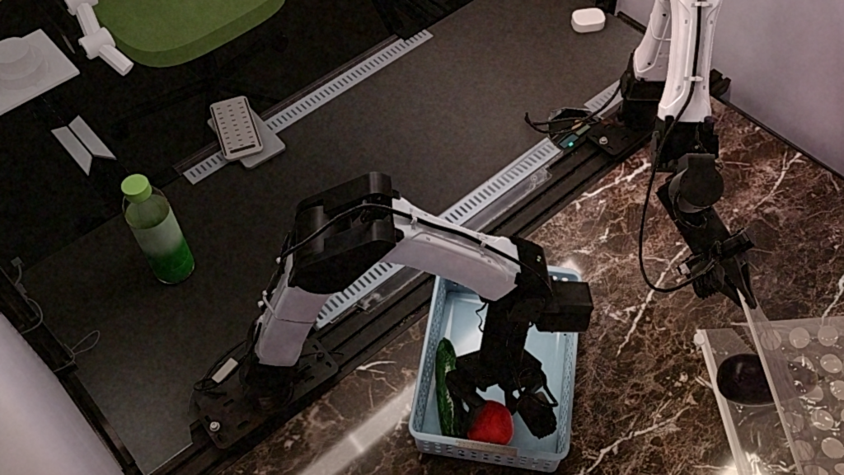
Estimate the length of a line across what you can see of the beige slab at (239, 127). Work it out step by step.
Actual size ~ 7.0 cm
Edge pixels: (217, 134), (255, 123)
Size in pixels = sqrt((255 - 217)**2 + (134 - 123)**2) = 40 px
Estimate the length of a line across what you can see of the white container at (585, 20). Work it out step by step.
Actual size ~ 6.5 cm
Edge pixels: (571, 22), (604, 18)
Size in pixels = sqrt((604 - 571)**2 + (22 - 18)**2) = 33 px
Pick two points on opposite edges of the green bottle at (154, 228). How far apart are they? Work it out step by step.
Actual size ~ 6.3 cm
Edge pixels: (136, 238), (175, 218)
Size in pixels = sqrt((175 - 136)**2 + (238 - 218)**2) = 44 px
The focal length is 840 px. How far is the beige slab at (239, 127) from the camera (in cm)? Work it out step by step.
Distance from the camera = focal length * actual size / size in pixels = 840 * 7.0 / 40 = 147.0 cm
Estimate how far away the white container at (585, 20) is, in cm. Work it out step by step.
Distance from the camera = focal length * actual size / size in pixels = 840 * 6.5 / 33 = 165.5 cm
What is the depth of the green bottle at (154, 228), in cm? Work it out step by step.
Distance from the camera = focal length * actual size / size in pixels = 840 * 6.3 / 44 = 120.3 cm
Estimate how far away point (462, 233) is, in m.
0.928
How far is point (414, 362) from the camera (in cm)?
125.1
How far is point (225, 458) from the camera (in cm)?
118.2
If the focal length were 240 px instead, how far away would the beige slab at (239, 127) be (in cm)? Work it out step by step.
Distance from the camera = focal length * actual size / size in pixels = 240 * 7.0 / 40 = 42.0 cm
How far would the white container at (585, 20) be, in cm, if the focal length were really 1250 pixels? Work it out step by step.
Distance from the camera = focal length * actual size / size in pixels = 1250 * 6.5 / 33 = 246.2 cm
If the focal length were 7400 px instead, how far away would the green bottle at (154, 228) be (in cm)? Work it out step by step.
Distance from the camera = focal length * actual size / size in pixels = 7400 * 6.3 / 44 = 1059.5 cm
